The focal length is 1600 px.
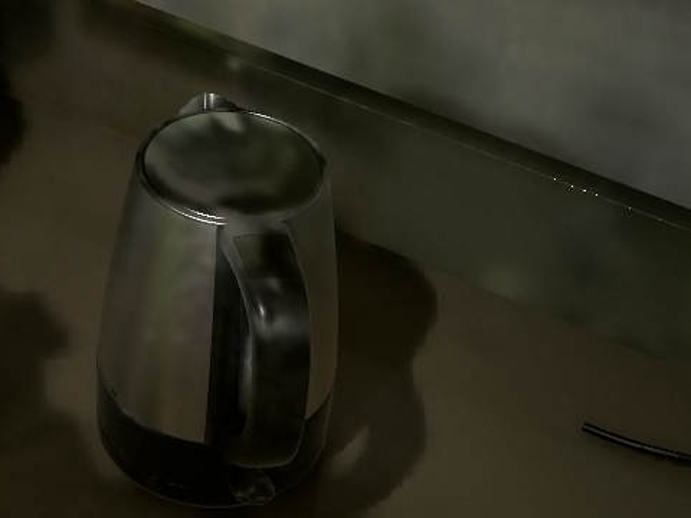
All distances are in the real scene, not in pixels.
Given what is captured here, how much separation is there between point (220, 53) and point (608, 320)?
0.31 metres

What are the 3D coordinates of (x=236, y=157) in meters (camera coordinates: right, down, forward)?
(-0.056, -0.052, 0.828)

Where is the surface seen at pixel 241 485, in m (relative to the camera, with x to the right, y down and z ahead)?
(-0.056, 0.122, 0.863)

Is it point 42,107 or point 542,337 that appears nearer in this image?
point 542,337

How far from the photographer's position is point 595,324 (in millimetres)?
1053

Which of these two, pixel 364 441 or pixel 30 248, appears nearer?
pixel 364 441

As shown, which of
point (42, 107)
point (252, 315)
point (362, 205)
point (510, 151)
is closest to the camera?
point (252, 315)

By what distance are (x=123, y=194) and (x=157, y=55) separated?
100 mm

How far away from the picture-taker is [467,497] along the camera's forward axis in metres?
0.94

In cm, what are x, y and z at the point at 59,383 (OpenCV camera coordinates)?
(-17.3, 7.5, 96.7)

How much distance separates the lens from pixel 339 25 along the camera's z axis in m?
1.04

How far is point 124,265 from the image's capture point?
0.84m

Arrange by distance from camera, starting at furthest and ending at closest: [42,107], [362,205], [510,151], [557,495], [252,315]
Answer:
[42,107] → [362,205] → [510,151] → [557,495] → [252,315]

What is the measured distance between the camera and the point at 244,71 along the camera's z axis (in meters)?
1.07

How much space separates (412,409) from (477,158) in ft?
0.54

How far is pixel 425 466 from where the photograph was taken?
3.117 ft

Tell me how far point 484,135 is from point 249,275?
1.018 ft

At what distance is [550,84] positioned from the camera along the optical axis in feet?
3.25

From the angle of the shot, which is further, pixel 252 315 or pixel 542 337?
pixel 542 337

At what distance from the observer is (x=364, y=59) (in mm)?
1044

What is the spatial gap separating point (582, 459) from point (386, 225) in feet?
0.72

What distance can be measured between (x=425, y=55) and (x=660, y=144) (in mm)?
159

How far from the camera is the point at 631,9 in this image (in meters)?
0.94
